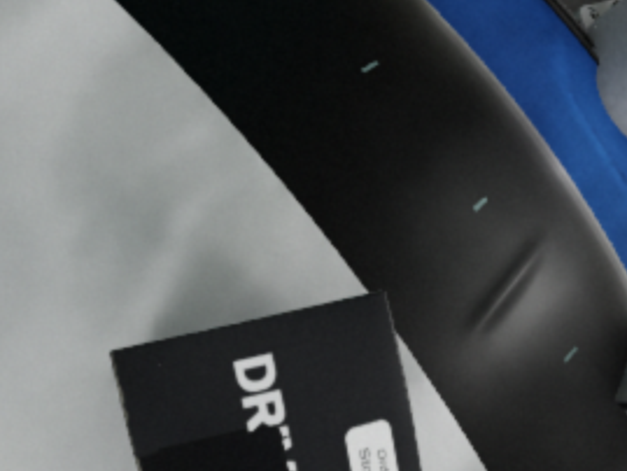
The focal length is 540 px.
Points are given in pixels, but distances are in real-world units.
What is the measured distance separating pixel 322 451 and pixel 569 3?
0.560 metres

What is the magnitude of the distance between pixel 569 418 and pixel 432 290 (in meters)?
0.114

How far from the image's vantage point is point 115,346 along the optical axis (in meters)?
0.128

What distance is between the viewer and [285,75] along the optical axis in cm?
28.3

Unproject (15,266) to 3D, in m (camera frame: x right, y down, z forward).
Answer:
(-0.077, 0.007, 0.126)

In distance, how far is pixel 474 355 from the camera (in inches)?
10.66

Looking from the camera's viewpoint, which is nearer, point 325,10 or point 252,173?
point 252,173

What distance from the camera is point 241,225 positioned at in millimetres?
145

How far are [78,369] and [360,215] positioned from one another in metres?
0.175

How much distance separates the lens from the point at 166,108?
0.148 metres

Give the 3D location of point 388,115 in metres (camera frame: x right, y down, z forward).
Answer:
(0.042, -0.065, 0.293)

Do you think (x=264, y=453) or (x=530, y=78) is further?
(x=530, y=78)

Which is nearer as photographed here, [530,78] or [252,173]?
[252,173]

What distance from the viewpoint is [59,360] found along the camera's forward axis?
0.123 metres

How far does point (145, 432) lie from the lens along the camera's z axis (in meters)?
0.076

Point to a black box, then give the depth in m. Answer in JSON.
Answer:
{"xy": [236, 425], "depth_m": 0.080}

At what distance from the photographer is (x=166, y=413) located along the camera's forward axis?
7.8 cm
